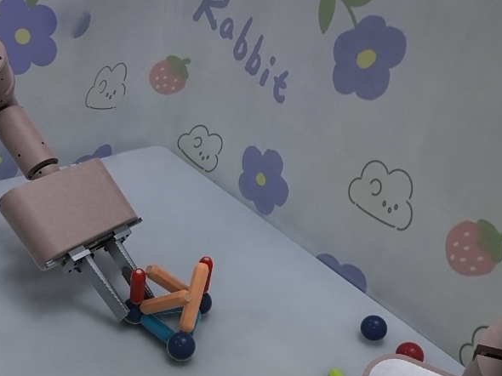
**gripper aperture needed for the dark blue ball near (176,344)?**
About 33 mm.

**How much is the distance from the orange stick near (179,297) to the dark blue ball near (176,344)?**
About 59 mm.

